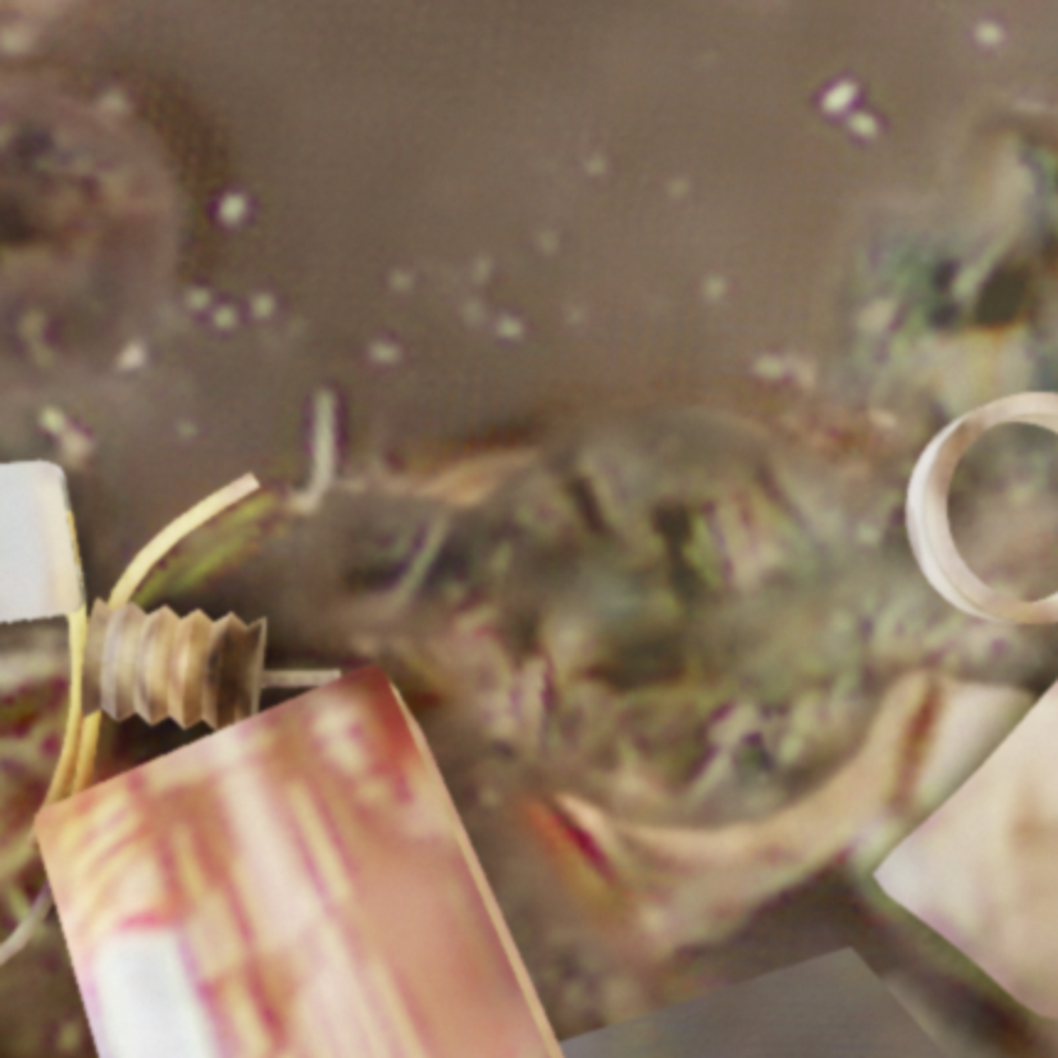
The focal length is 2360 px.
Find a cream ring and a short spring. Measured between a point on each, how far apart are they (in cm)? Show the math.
Cream ring: at (930, 531), depth ≈ 29.0 cm
Short spring: at (191, 662), depth ≈ 27.6 cm
Difference in the image plane ≈ 8.9 cm
Depth difference = 29.0 - 27.6 = 1.4 cm
Distance = √(difference in the image plane² + depth difference²) = √(8.9² + 1.4²) = 9.0 cm
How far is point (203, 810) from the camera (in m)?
0.263
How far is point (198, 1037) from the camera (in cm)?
24.2
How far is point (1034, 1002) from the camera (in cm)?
28.4
